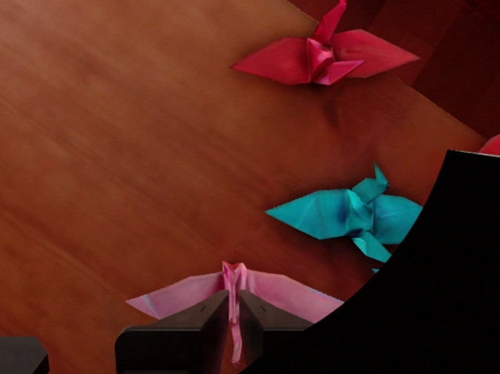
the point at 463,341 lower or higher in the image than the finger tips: lower
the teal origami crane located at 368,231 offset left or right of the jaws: 9 centimeters to the right
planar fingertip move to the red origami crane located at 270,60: 2 centimeters to the right, 13 centimeters up
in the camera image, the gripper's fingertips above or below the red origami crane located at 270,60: below
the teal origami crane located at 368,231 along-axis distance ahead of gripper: 6 centimeters
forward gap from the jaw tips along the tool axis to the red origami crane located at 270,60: 8 centimeters
